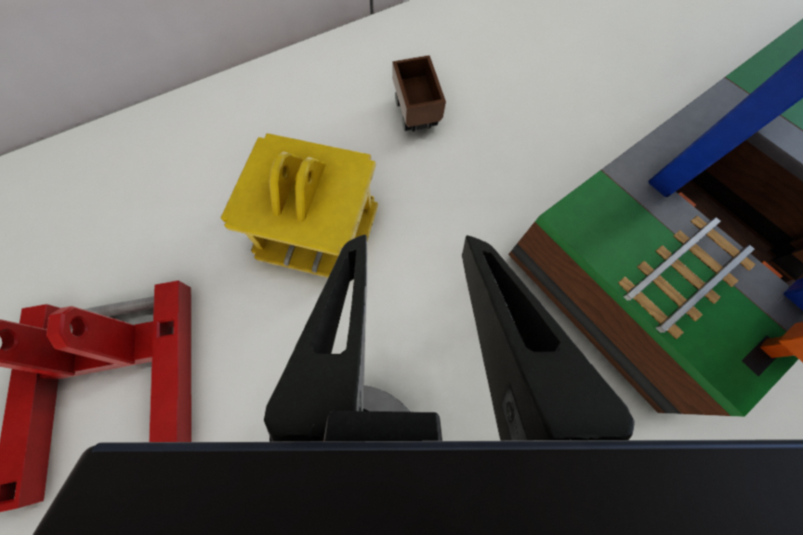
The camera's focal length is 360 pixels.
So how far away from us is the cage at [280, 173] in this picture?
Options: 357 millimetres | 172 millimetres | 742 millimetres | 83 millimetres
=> 172 millimetres
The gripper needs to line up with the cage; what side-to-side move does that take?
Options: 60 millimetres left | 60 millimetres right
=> 60 millimetres left
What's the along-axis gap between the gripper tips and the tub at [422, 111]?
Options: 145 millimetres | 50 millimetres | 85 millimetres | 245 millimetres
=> 145 millimetres
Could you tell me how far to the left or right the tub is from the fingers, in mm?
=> 15 millimetres right
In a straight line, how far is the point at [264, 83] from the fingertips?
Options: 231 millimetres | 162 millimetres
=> 231 millimetres
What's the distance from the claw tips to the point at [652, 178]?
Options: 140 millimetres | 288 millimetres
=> 140 millimetres
